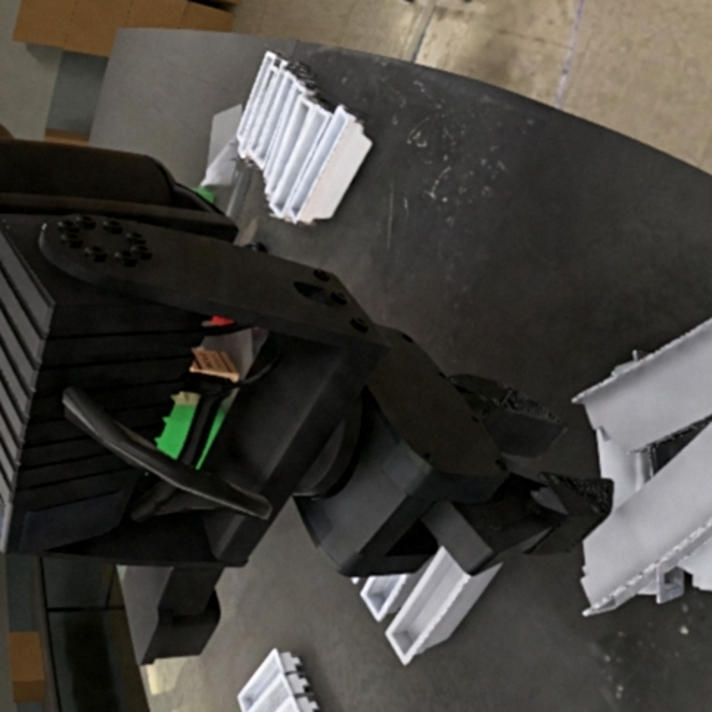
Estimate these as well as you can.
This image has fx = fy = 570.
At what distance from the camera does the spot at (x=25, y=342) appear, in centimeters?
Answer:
about 10.6 cm
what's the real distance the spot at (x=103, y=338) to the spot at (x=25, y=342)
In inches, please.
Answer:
about 0.7 in
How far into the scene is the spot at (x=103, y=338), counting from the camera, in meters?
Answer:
about 0.109 m
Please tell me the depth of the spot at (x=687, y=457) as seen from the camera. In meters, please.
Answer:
about 0.247 m
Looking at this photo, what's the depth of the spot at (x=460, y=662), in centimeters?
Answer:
about 40.3 cm
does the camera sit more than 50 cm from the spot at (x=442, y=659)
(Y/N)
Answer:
N
